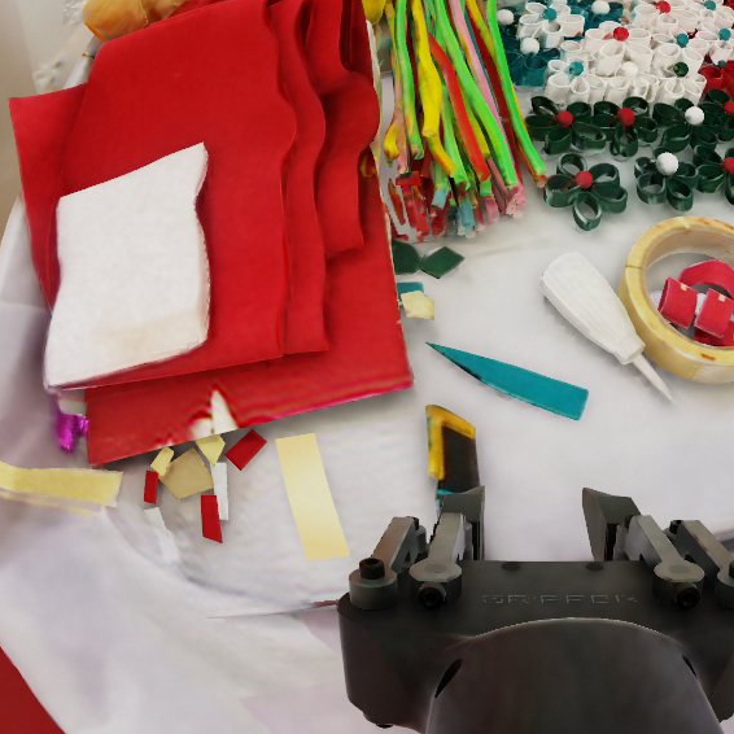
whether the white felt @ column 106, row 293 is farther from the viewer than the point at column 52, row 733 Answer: no
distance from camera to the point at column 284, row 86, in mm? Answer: approximately 305 mm
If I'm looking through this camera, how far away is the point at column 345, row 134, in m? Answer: approximately 0.32 m
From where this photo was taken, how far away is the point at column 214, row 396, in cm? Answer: approximately 30 cm
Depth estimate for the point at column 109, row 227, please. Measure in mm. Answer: approximately 311 mm
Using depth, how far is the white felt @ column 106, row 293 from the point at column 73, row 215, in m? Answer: approximately 0.06 m
